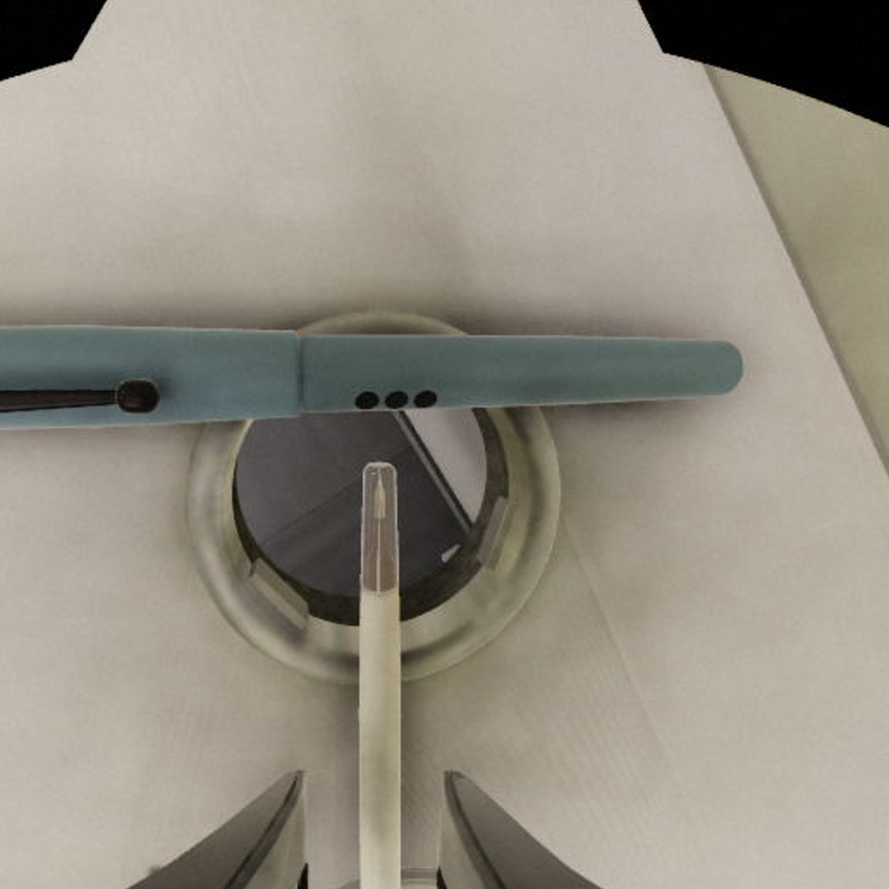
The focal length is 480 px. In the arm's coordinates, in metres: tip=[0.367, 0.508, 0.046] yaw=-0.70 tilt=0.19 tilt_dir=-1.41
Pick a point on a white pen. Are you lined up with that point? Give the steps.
White pen: pixel (379, 827)
Where the gripper would land: (365, 782)
Gap right in the picture ≈ 0.003 m
Gap up in the picture ≈ -0.008 m
Picture right, in the arm's axes = (cos(yaw), sin(yaw)) = (cos(-0.70), sin(-0.70)) = (0.765, -0.644)
Picture up, in the arm's axes = (-sin(yaw), cos(yaw)) = (0.644, 0.765)
Move = gap right · picture right + gap up · picture up = 0.003 · (0.765, -0.644) + (-0.008) · (0.644, 0.765) = (-0.003, -0.008) m
Target = tip + move = (0.367, 0.508) + (-0.003, -0.008) = (0.364, 0.500) m
Length of the move = √((-0.003)² + (-0.008)²) = 0.009 m
Lined up (within 0.02 m)? 0.009 < 0.02, so yes
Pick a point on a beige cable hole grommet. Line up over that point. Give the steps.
Beige cable hole grommet: pixel (248, 611)
Where the gripper would land: (365, 782)
Gap right in the picture ≈ -0.020 m
Gap up in the picture ≈ 0.029 m
Picture right, in the arm's axes = (cos(yaw), sin(yaw)) = (cos(-0.70), sin(-0.70)) = (0.765, -0.644)
Picture up, in the arm's axes = (-sin(yaw), cos(yaw)) = (0.644, 0.765)
Move = gap right · picture right + gap up · picture up = -0.020 · (0.765, -0.644) + 0.029 · (0.644, 0.765) = (0.003, 0.035) m
Target = tip + move = (0.367, 0.508) + (0.003, 0.035) = (0.370, 0.543) m
Length of the move = √(0.003² + 0.035²) = 0.035 m
Lined up before the move (within 0.02 m)? 0.035 ≥ 0.02, so no
